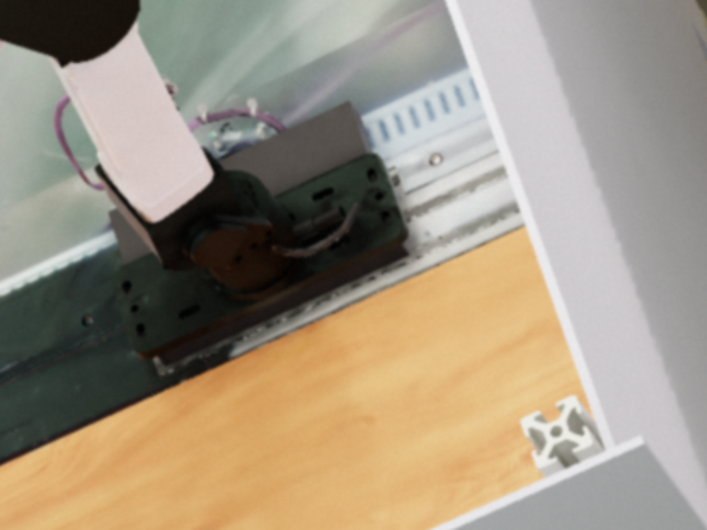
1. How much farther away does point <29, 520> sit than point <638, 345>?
0.97 m
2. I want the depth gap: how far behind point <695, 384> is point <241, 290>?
0.79 m
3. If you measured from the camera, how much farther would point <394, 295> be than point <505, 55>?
0.96 m
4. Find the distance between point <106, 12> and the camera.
4.16 m
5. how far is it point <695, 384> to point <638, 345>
0.17 m
